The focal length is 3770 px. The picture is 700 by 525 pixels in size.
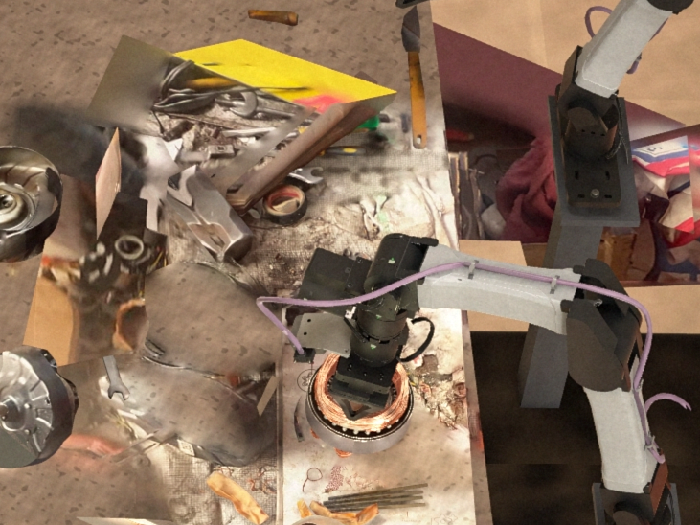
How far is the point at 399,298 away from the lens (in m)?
4.265

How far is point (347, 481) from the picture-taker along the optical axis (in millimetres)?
4605

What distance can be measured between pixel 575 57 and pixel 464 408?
0.483 m

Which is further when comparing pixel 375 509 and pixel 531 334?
pixel 531 334

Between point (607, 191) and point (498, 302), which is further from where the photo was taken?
point (607, 191)

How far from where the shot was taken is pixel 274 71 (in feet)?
16.064

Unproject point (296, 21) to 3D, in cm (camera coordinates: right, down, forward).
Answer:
(-7.2, -32.3, 505.4)

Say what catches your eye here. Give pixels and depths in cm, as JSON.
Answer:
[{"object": "flat yellow panel", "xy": [327, 89], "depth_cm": 489.6}, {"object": "black motor housing cup", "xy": [19, 206], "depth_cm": 478.7}, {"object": "grey motor cover", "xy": [31, 399], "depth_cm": 450.9}]

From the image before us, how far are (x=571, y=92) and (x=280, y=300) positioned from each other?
2.415 feet

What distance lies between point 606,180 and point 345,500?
1.977 feet

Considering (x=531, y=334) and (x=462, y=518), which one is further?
(x=531, y=334)

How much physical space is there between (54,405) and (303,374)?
354 mm

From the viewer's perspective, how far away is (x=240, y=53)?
16.020 ft

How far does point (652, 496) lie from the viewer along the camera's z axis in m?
4.427

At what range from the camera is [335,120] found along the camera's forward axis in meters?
4.909

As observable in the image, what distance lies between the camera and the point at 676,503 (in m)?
4.627

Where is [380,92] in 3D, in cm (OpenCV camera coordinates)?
(4.0, -21.9, 486.2)

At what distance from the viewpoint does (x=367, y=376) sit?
4392mm
